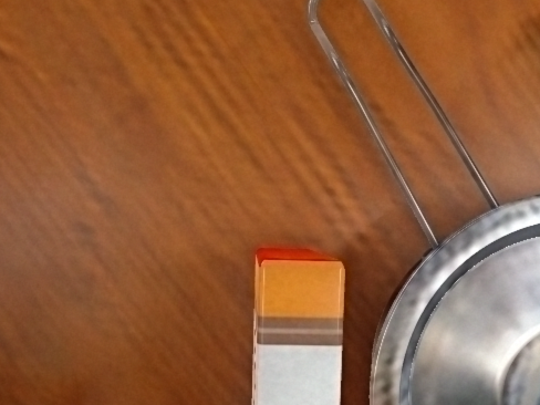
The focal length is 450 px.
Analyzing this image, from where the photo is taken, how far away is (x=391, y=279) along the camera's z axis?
138 millimetres

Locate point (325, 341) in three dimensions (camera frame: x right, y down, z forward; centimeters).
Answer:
(1.1, 2.9, 8.9)

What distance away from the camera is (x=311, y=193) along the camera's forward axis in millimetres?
139

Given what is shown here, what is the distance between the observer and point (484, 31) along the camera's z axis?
5.67 inches

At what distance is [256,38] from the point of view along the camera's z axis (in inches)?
5.54

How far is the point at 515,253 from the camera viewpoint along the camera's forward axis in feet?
0.37

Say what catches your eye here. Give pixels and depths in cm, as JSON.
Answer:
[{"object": "silver metal pot", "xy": [374, 12], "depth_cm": 11.5}]

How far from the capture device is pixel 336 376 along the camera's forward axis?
8.8 centimetres

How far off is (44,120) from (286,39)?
7.5 centimetres

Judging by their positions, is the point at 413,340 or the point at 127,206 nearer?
the point at 413,340

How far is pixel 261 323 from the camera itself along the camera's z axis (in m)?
0.09

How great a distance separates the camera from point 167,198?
0.14 meters

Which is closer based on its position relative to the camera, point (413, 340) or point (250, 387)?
point (413, 340)

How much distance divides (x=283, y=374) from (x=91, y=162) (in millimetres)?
87

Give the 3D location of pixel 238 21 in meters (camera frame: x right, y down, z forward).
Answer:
(-0.009, -0.052, 0.141)

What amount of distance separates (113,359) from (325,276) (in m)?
0.08

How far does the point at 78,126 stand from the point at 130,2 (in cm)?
3.9
